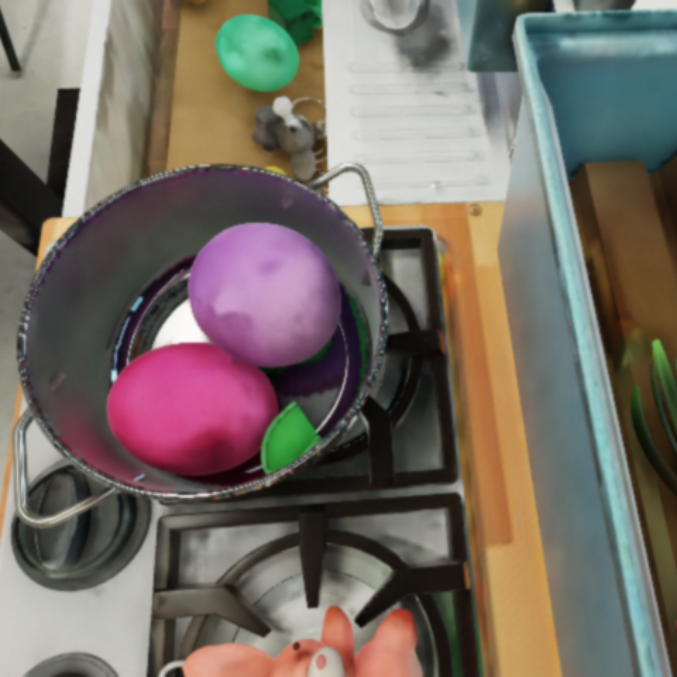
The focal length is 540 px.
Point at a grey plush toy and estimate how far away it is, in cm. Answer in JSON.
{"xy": [298, 134], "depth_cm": 41.6}
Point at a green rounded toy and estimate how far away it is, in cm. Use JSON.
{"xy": [240, 52], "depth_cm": 41.1}
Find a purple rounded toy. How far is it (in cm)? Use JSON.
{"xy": [264, 289], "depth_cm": 20.3}
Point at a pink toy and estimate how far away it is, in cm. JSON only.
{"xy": [189, 382], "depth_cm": 21.0}
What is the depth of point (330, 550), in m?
0.252
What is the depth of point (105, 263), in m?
0.224
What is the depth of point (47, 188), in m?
0.825
